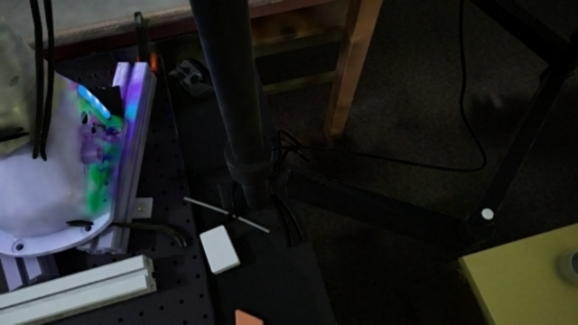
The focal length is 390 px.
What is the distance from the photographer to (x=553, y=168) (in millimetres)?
1375

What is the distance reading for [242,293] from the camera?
501 millimetres

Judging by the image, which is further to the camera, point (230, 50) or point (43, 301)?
point (43, 301)

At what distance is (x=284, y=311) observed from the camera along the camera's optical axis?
0.494 meters

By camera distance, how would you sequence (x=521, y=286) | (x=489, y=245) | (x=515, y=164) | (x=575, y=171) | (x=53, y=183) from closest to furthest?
(x=515, y=164) → (x=53, y=183) → (x=521, y=286) → (x=489, y=245) → (x=575, y=171)

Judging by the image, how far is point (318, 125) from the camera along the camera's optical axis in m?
1.429

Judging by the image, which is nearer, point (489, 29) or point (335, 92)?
point (335, 92)

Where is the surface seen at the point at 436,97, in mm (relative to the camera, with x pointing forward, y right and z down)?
(1482, 562, -246)

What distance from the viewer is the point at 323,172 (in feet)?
4.447

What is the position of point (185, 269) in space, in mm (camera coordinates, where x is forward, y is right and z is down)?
(500, -133, 137)

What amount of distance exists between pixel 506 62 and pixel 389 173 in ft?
2.303

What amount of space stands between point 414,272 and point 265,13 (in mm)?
905

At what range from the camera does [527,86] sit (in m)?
1.509

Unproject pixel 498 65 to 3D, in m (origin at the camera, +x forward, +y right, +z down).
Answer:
(1.546, 0.830, -0.385)

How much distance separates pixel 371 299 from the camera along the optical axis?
1195mm

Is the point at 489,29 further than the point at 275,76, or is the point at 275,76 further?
the point at 489,29

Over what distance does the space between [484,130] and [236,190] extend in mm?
1199

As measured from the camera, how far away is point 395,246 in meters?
1.258

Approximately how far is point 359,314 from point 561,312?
1.801 feet

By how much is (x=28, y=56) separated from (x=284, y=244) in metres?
0.361

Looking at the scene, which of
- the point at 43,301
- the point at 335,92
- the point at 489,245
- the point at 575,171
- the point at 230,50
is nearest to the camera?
the point at 230,50

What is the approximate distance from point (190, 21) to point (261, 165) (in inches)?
18.63

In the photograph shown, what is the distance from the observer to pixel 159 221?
524 millimetres
